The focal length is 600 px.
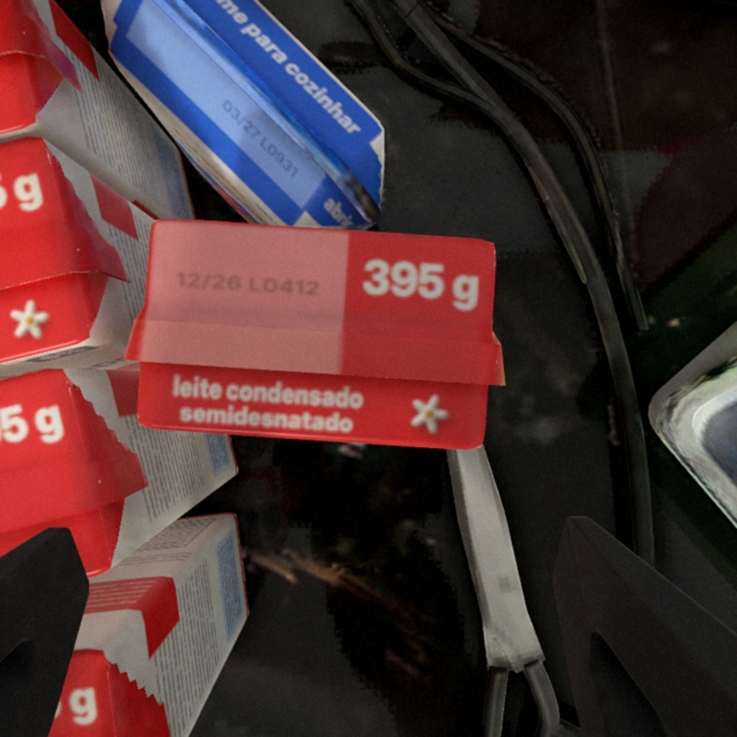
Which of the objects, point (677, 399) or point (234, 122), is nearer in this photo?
point (234, 122)

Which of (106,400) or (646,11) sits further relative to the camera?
(646,11)

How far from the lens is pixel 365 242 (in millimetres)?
112

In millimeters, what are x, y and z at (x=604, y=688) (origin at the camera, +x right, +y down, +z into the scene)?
(29, 40, 74)

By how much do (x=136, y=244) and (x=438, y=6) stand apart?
0.157 metres

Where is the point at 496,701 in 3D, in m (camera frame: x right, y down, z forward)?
(0.046, 0.119, 0.212)

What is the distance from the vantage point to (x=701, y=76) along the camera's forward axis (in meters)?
0.227

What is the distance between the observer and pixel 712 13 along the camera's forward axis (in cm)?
22.8

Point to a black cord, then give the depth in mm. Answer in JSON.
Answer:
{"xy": [530, 78], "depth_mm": 222}

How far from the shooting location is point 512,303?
0.226 m

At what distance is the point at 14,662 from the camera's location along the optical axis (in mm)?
79

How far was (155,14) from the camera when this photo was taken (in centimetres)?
13.6

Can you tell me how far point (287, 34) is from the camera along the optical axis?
14.5 cm

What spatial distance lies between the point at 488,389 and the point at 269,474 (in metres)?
0.089

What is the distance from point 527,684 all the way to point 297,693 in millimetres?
87

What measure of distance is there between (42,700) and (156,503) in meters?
0.061

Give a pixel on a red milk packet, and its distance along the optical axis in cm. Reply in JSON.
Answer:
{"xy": [243, 305], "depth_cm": 11.2}

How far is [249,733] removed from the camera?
0.734ft

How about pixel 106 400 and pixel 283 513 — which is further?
pixel 283 513
